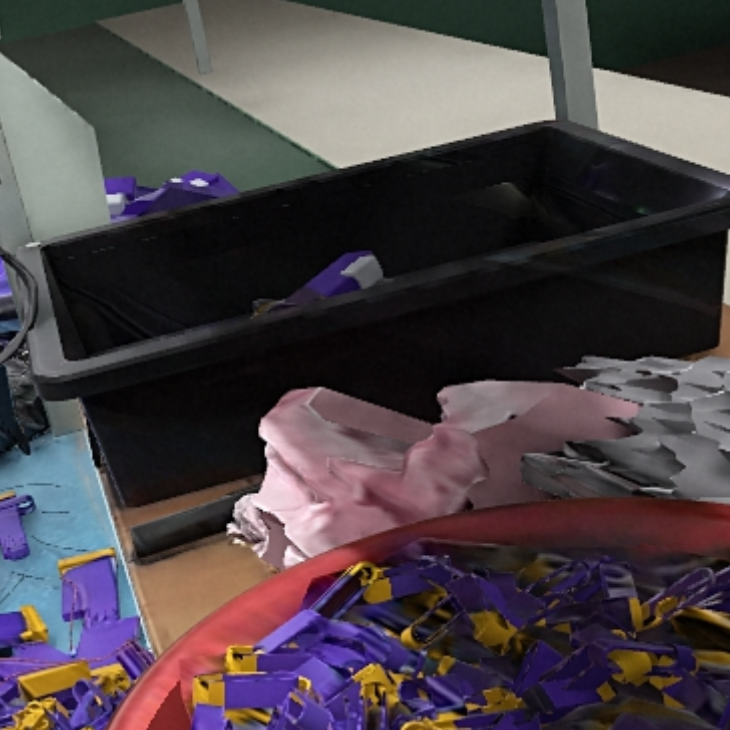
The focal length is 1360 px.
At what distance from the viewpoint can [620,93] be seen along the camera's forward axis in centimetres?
186.6

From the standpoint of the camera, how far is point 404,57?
251.1cm

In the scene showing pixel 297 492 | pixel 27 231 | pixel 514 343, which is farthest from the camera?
pixel 27 231

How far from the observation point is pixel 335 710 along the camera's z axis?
20.00 inches

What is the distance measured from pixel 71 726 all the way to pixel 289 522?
0.473 feet

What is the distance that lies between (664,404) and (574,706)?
222 mm

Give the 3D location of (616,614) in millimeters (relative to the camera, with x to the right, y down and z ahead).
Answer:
(97, 97, 524)

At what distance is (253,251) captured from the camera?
3.354ft

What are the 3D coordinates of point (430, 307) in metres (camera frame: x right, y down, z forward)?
(0.036, -0.032, 0.760)

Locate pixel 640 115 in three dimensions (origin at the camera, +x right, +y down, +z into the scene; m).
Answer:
(0.345, -0.312, 1.718)

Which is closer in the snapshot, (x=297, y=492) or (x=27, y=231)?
(x=297, y=492)

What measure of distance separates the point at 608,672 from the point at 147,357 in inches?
12.53

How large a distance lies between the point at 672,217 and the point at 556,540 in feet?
0.830

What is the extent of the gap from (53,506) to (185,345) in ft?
0.866

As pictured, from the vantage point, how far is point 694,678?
0.476 meters

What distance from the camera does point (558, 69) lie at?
3.531 feet

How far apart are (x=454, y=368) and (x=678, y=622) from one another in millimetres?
290

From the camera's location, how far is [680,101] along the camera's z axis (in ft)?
5.750

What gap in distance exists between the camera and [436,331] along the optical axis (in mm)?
768

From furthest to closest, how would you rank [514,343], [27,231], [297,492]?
[27,231] → [514,343] → [297,492]

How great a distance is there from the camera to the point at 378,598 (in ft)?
1.870

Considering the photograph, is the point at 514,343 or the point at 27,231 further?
the point at 27,231
